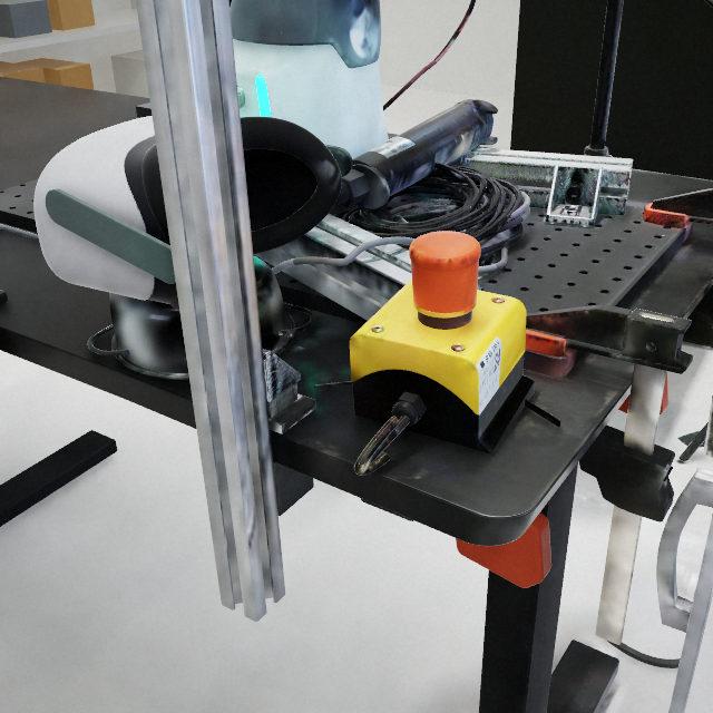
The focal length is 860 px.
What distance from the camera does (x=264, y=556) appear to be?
1.718 ft

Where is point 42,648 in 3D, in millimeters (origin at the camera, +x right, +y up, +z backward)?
(-464, -432, -1272)

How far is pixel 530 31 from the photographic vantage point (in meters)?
1.940

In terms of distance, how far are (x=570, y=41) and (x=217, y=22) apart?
1711mm

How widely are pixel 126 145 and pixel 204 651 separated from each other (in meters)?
0.944

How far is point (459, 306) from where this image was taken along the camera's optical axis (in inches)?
17.88

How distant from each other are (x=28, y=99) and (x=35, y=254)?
65.9 centimetres

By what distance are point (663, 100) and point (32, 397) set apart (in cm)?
152.6

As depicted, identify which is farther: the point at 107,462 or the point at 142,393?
the point at 107,462

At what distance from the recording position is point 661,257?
67.4cm

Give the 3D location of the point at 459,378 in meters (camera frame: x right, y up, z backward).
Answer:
(0.053, -0.011, -0.446)

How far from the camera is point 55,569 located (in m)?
1.420

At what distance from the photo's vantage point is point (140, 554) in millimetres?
1449

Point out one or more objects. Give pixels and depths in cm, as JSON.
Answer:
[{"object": "yellow emergency stop box", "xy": [403, 357], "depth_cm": 45.8}, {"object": "black cylinder", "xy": [464, 133], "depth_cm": 76.0}, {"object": "grey cable", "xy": [349, 257], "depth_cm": 55.7}]

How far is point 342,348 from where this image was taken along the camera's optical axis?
1.885 ft

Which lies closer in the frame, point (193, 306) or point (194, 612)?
point (193, 306)

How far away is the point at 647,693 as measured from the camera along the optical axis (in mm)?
1182

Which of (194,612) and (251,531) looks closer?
(251,531)
